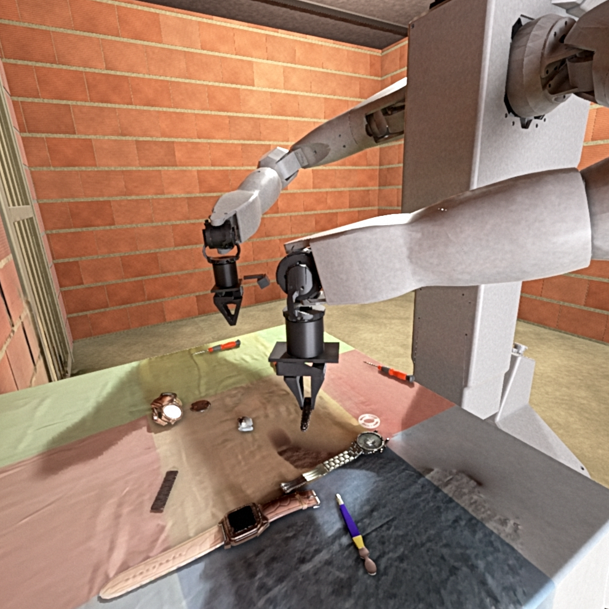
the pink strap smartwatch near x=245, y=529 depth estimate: 41 cm
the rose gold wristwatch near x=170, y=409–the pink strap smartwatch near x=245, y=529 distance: 30 cm
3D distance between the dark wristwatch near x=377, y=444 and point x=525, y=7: 77 cm
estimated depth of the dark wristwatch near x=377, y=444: 55 cm
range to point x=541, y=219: 31 cm
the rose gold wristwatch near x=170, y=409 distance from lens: 64 cm
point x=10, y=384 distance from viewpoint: 111 cm
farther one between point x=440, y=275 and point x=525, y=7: point x=525, y=7
